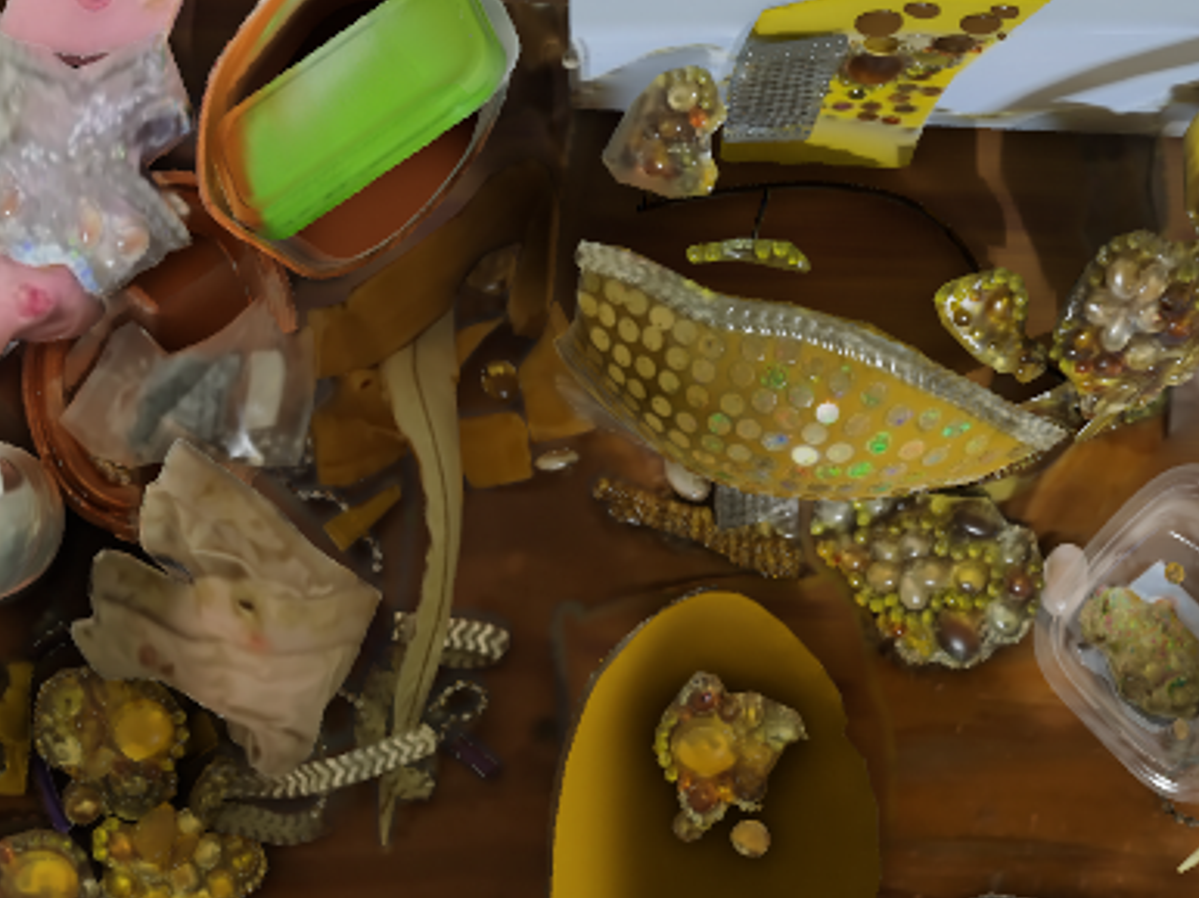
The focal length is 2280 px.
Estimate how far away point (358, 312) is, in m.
1.095
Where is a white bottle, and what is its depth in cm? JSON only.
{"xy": [7, 508], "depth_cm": 100.9}
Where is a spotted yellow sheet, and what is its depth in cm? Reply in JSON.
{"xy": [815, 104], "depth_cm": 102.0}
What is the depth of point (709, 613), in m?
1.053
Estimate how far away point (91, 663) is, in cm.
106.7
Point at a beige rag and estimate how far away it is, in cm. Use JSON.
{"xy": [228, 635], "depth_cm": 106.4}
